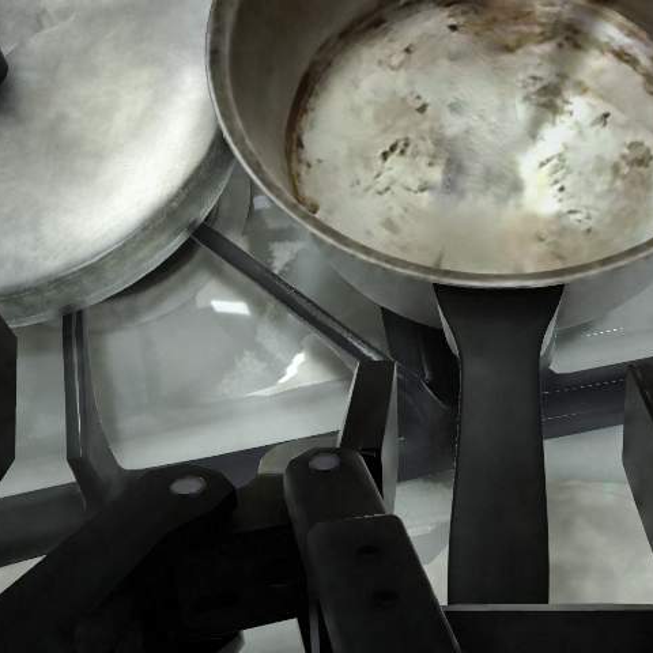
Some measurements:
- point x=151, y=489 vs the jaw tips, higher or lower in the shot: Lower.
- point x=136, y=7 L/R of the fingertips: Left.
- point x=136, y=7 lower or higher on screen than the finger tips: Higher.
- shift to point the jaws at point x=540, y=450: Right by 0.4 in, then down by 1.2 in.
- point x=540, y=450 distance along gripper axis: 1.5 in.
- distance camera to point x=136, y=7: 13.1 in.
